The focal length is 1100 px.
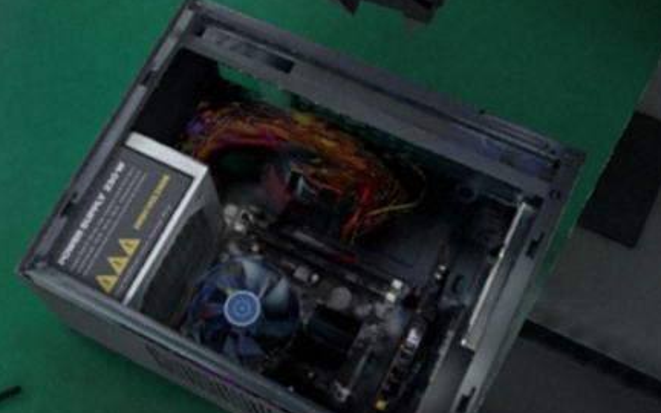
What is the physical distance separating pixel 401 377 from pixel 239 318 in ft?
0.45

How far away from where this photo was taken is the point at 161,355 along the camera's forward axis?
82.6 centimetres

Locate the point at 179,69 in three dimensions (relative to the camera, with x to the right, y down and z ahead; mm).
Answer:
(-133, -120, 952)

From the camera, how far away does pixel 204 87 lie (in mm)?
1031

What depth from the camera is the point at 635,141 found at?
161.5cm

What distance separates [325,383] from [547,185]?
25.2cm

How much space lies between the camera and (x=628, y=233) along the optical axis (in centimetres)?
156.7

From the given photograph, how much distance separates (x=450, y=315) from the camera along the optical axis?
95.0 cm

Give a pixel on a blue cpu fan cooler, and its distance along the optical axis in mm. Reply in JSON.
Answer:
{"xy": [262, 318], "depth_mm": 900}

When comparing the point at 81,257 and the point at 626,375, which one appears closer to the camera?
the point at 81,257

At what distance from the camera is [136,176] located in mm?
848

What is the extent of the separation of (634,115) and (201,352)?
3.346 feet

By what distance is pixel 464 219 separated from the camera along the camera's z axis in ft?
3.26

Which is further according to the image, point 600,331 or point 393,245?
point 600,331

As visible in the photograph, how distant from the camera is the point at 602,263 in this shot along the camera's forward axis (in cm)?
156.0

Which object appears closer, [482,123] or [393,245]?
[482,123]

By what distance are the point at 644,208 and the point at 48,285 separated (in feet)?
3.27

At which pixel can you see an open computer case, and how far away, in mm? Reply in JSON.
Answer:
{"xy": [367, 389], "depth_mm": 930}

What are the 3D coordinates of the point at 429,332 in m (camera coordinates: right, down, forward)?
(0.082, 0.106, 0.945)
